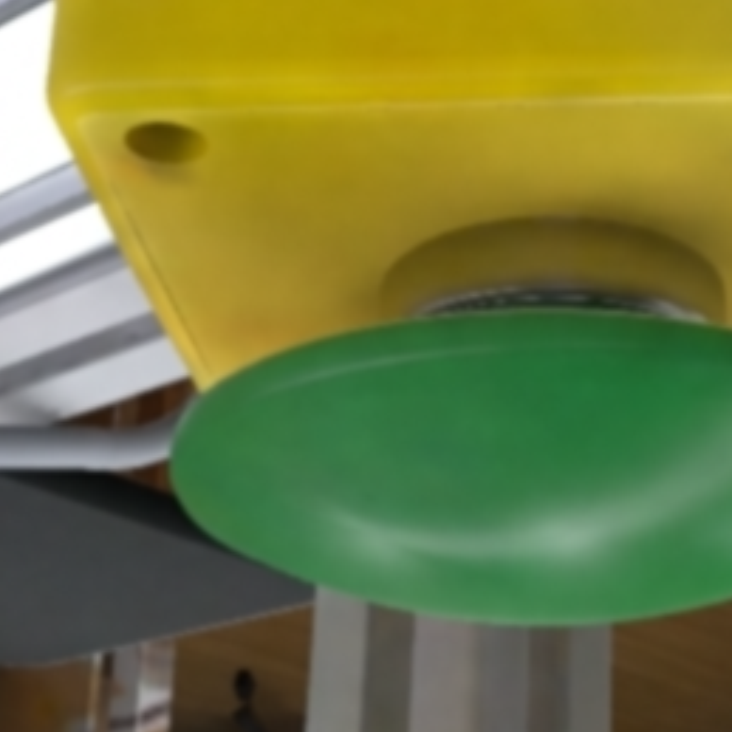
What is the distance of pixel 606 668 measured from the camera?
0.261m

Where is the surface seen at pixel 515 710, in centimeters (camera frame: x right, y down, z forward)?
(1.9, 4.4, 24.4)

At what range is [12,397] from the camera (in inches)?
14.59

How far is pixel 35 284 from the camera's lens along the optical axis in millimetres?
330

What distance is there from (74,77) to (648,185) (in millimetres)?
43

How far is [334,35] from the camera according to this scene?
13.6 centimetres

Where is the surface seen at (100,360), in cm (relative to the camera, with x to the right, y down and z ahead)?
(-4.7, -0.1, 35.3)

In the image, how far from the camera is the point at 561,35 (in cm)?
13.4

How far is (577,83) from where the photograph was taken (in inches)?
5.24

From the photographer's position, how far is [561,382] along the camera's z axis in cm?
13.1

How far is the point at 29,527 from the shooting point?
1397 millimetres

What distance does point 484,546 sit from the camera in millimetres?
146

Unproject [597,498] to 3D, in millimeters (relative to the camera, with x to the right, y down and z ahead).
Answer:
(17, 10, 139)
